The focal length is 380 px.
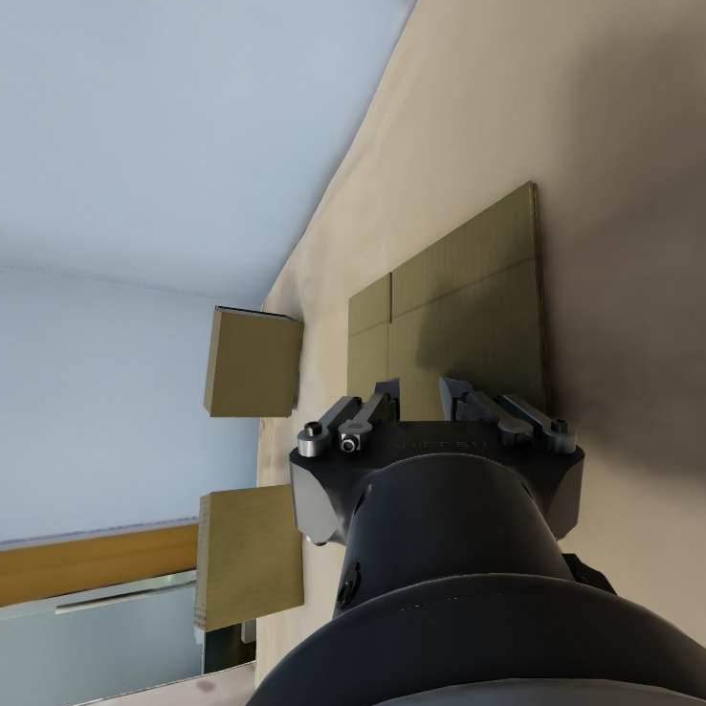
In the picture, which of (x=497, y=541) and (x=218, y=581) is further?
(x=218, y=581)

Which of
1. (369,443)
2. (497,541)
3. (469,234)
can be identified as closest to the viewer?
(497,541)

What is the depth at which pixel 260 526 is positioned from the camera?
1.441 ft

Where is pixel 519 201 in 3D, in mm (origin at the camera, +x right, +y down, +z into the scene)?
(86, -77, 182)

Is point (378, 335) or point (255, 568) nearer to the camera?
point (378, 335)

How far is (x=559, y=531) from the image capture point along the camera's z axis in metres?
0.10

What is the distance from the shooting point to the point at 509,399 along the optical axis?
13.9 centimetres

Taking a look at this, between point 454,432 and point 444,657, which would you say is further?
point 454,432

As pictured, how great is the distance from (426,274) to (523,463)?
17.2 cm

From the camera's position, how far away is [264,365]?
503 millimetres

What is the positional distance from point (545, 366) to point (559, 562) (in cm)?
12.1

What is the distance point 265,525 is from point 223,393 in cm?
16.4

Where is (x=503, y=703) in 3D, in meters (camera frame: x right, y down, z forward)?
(0.011, 0.025, 0.025)

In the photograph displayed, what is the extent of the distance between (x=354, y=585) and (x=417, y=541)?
1.2 cm

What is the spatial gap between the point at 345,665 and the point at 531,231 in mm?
186

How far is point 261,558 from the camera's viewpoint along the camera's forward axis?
1.400 ft

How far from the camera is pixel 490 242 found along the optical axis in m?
0.20

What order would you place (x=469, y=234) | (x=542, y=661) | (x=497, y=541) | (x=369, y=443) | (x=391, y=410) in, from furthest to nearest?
(x=469, y=234) > (x=391, y=410) > (x=369, y=443) > (x=497, y=541) > (x=542, y=661)

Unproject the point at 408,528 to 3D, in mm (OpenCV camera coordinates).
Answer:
(10, 31, 66)

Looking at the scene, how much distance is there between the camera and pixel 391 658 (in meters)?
0.03

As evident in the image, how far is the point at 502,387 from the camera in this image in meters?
0.18

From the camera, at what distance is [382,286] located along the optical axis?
0.31 metres

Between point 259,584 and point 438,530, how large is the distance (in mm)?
428
